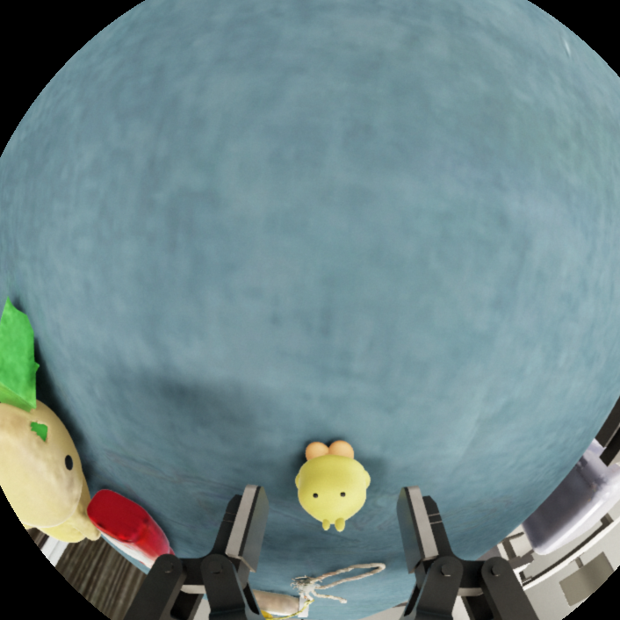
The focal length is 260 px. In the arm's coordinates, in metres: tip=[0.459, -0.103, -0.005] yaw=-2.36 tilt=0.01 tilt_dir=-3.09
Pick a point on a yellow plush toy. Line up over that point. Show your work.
Yellow plush toy: pixel (71, 444)
Where the gripper would land: (332, 466)
Gap right in the picture ≈ -0.206 m
Gap up in the picture ≈ -0.018 m, ignoring height (the point only appears above the landing spot because of the viewpoint)
Picture right, in the arm's axes = (cos(yaw), sin(yaw)) = (cos(-2.36), sin(-2.36)) = (-0.710, -0.704)
Picture up, in the arm's axes = (-sin(yaw), cos(yaw)) = (0.704, -0.710)
Move = gap right * picture right + gap up * picture up = -0.206 * (-0.710, -0.704) + (-0.018) * (0.704, -0.710) = (0.134, 0.158) m
Goal = tip + move = (0.459, -0.103) + (0.134, 0.158) = (0.593, 0.055) m
Length of the move = sqrt(0.134^2 + 0.158^2) = 0.207 m
Lined up to begin with (within 0.02 m)? 0.207 >= 0.02, so no
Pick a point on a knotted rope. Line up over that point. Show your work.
Knotted rope: pixel (305, 587)
Where the gripper would land: (332, 466)
Gap right in the picture ≈ -0.034 m
Gap up in the picture ≈ -0.250 m
Picture right, in the arm's axes = (cos(yaw), sin(yaw)) = (cos(-2.36), sin(-2.36)) = (-0.710, -0.704)
Picture up, in the arm's axes = (-sin(yaw), cos(yaw)) = (0.704, -0.710)
Move = gap right * picture right + gap up * picture up = -0.034 * (-0.710, -0.704) + (-0.250) * (0.704, -0.710) = (-0.152, 0.201) m
Goal = tip + move = (0.459, -0.103) + (-0.152, 0.201) = (0.307, 0.098) m
Length of the move = sqrt((-0.152)^2 + 0.201^2) = 0.252 m
Lined up to begin with (within 0.02 m)? 0.252 >= 0.02, so no
